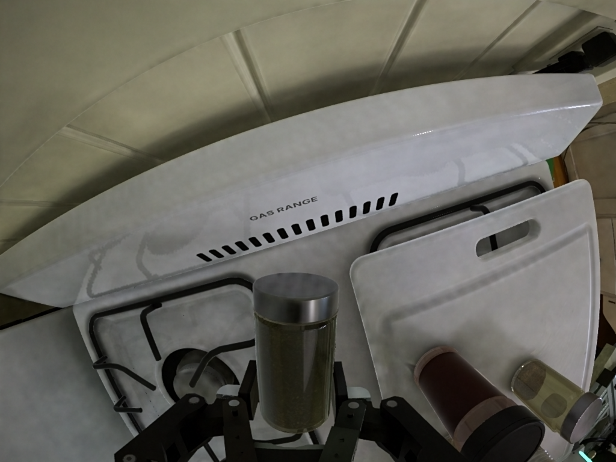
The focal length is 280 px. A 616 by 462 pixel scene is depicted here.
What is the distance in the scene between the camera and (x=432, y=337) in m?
0.21

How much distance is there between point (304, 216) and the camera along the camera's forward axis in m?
0.19

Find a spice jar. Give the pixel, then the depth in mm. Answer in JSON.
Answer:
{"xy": [296, 359], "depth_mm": 128}

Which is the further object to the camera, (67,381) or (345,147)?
(67,381)

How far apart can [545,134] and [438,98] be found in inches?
5.07

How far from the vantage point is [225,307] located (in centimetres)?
27.5

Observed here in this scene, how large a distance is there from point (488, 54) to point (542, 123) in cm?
6.6

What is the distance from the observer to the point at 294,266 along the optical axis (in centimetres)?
24.8

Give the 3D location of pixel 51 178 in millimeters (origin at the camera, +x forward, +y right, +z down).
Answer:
(116, -151, -31)

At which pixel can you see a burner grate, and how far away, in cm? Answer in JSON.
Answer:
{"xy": [245, 283], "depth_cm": 24.7}

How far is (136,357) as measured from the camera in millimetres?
279

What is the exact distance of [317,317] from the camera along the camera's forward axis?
12.8 cm

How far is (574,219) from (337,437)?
0.29 meters

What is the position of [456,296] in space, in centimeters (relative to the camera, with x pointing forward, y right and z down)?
(20.4, 12.0, 5.4)

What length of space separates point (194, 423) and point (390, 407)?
0.308 ft

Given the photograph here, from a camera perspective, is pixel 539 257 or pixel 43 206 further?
pixel 539 257

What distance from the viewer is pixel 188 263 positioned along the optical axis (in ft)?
0.70

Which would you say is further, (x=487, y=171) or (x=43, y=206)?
(x=487, y=171)

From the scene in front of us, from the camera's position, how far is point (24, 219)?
5.41 inches
